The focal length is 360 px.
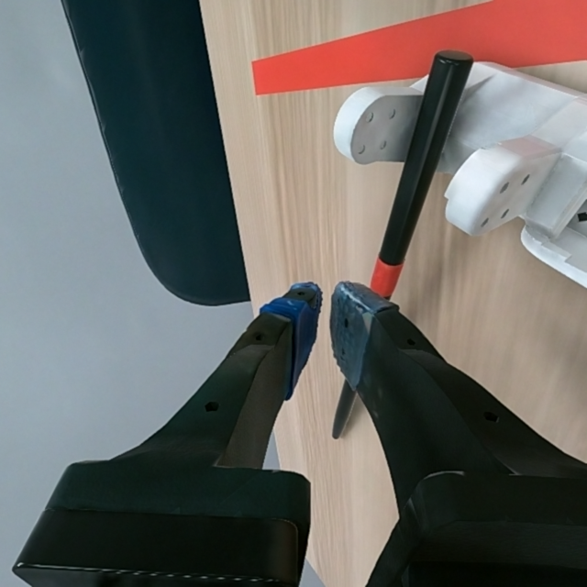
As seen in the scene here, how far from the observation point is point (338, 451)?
13.40 inches

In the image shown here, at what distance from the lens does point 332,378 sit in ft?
0.99

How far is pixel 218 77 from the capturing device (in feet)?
0.92

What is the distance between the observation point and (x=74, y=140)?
2.967ft

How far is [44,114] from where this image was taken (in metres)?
0.90

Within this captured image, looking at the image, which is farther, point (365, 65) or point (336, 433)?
point (336, 433)

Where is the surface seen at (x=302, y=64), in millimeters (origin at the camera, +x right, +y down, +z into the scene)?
(5, -129, 202)

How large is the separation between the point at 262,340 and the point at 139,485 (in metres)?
0.04

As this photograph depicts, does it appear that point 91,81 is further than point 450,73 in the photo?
Yes

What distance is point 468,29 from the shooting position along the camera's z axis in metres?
0.13

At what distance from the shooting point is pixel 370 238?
20.7 centimetres

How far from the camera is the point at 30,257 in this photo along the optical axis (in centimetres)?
78.5

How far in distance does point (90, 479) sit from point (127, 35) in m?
0.40

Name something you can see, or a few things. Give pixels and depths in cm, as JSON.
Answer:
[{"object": "black rod", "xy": [404, 213], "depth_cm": 13.9}]

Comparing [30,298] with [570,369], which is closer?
[570,369]

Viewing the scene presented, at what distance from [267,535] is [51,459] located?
852 mm

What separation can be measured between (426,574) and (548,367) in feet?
0.44

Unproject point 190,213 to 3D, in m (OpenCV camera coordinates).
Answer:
(-0.112, -0.087, 0.391)
